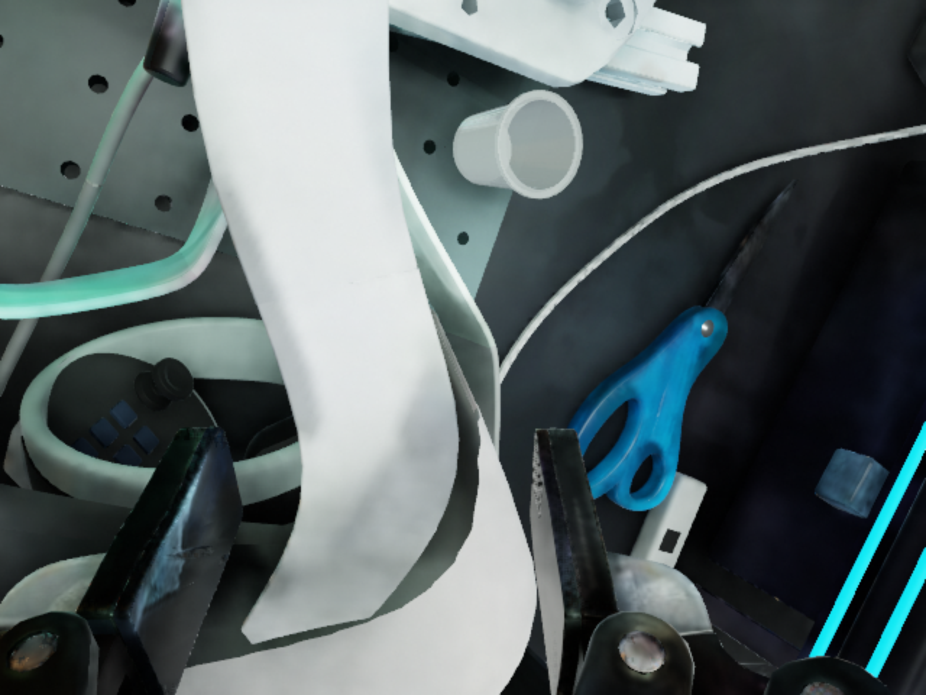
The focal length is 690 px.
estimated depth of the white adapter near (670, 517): 14.2 inches
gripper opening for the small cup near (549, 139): 1.8 inches
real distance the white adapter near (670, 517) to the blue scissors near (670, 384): 2.9 inches
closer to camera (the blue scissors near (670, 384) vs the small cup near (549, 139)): The small cup
